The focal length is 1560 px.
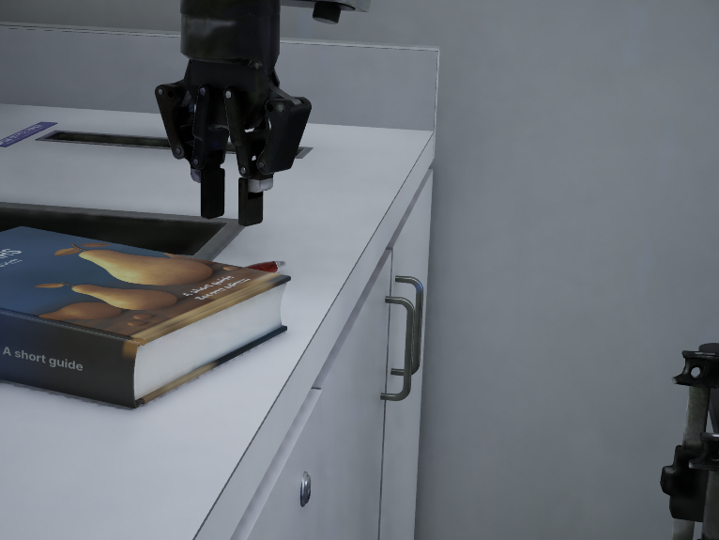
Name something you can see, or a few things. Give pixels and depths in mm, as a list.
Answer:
- hardcover book (149, 331): 959 mm

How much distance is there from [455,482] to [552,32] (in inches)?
24.45

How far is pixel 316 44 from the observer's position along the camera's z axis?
1.979 metres

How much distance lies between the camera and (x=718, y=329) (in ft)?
6.648

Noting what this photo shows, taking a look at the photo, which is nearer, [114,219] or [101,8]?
[114,219]

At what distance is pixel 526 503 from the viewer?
212.2 centimetres

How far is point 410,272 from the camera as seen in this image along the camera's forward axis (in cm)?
179.5

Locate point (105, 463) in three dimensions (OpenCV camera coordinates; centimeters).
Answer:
(-14.0, 10.6, 85.9)

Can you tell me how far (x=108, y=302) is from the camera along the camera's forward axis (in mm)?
1013

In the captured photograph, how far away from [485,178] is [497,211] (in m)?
0.046

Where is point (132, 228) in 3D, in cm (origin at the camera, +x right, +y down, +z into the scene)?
(-21.1, -3.8, 144.9)

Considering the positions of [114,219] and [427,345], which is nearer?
[114,219]

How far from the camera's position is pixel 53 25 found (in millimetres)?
2050

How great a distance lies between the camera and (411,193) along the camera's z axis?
175.1 cm

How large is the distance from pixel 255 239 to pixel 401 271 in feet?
1.092

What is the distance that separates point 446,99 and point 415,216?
10.23 inches

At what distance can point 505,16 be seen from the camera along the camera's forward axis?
196.8 centimetres

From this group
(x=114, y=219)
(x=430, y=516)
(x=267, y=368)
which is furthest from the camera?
(x=430, y=516)
